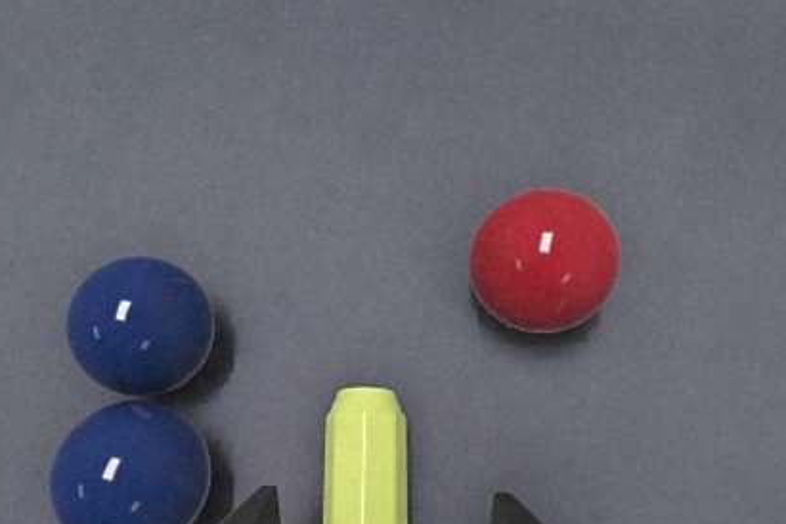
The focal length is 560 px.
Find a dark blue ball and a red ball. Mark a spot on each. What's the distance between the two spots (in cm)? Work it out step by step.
Dark blue ball: at (146, 477), depth ≈ 11.3 cm
Red ball: at (553, 243), depth ≈ 11.8 cm
Gap across the image ≈ 9.7 cm
Depth gap = 11.8 - 11.3 = 0.5 cm
Total distance = √(gap across the image² + depth gap²) = √(9.7² + 0.5²) = 9.7 cm
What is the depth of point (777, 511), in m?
0.132
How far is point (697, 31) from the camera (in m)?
0.169
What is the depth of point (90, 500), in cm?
11.0
